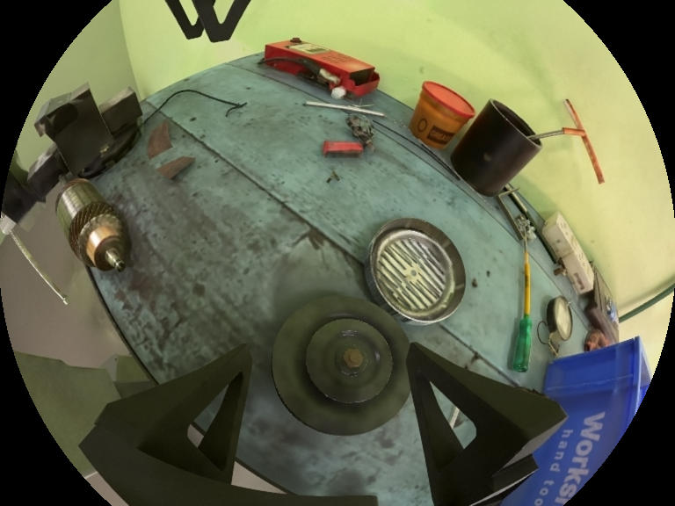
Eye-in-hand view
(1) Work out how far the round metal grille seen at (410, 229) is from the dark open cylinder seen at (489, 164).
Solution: 0.194m
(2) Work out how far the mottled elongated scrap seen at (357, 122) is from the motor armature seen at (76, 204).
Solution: 0.402m
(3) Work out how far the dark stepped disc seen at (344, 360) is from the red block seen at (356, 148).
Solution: 0.264m
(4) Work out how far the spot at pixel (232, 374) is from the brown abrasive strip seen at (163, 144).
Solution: 0.356m
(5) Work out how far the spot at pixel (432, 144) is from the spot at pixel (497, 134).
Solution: 0.129m
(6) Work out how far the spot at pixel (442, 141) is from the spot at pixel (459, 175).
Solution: 0.069m
